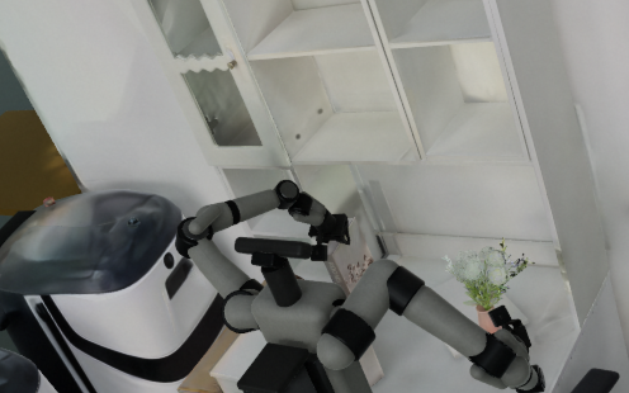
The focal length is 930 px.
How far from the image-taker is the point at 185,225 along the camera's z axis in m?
2.236

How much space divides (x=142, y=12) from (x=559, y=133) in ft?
3.627

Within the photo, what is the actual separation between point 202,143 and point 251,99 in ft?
0.941

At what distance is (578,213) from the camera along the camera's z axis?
7.590 ft

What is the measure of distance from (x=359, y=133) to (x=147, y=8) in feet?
2.122

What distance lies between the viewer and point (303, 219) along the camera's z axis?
2.424 meters

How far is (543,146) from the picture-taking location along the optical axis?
212.9 cm

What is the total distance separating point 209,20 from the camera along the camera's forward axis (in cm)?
234.1

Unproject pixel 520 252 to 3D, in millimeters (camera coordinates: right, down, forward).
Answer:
(577, 159, 2622)

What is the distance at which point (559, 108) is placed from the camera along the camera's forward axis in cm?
219.6

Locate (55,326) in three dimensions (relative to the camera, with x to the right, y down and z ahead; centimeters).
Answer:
(-84.2, 42.1, 298.7)

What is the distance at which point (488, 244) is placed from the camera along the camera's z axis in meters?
2.664

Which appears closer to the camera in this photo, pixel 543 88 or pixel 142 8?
pixel 543 88

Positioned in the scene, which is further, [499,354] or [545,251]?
[545,251]

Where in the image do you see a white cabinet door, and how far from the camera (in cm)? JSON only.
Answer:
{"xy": [178, 15], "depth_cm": 240.1}

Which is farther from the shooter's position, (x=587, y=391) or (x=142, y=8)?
(x=142, y=8)

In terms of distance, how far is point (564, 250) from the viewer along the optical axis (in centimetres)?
225.2

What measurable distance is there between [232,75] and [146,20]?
27.8 centimetres
